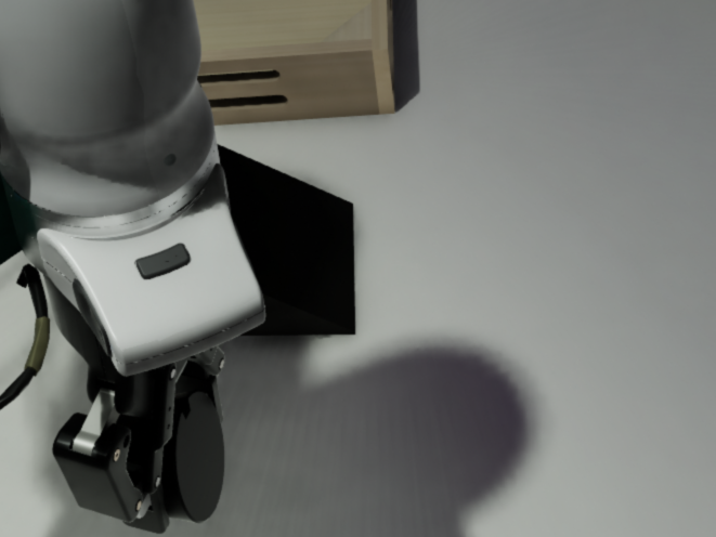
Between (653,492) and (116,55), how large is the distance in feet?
1.408

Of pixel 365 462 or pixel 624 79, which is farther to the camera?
pixel 624 79

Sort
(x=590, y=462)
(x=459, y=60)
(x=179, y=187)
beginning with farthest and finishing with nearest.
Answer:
1. (x=459, y=60)
2. (x=590, y=462)
3. (x=179, y=187)

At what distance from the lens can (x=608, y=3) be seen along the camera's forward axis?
1.431 meters

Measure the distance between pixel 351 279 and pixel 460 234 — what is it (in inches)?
2.60

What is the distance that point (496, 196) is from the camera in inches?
52.94

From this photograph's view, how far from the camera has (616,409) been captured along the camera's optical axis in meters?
1.247

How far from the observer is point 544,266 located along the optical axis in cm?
131.0

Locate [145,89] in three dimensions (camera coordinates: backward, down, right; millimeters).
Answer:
(-923, -67, -79)

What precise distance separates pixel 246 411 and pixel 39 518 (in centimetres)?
11.8

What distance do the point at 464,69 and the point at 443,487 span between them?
28.6 cm

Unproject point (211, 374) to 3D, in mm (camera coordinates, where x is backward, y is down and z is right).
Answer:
(-1144, 49, -68)

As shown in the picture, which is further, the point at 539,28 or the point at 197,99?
the point at 539,28

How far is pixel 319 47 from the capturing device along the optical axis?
1.357 m

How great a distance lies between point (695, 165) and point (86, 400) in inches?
13.90

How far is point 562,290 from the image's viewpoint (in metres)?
1.299

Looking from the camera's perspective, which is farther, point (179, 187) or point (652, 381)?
point (652, 381)

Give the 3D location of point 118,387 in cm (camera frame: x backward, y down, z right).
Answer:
(-105.3, 5.0, -10.2)

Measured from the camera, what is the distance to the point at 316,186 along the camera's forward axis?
136.1 centimetres

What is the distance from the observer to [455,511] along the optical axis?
1216 millimetres

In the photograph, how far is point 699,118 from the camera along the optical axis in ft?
4.488

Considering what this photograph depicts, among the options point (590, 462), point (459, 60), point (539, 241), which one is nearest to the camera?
point (590, 462)

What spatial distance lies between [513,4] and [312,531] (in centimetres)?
37.5
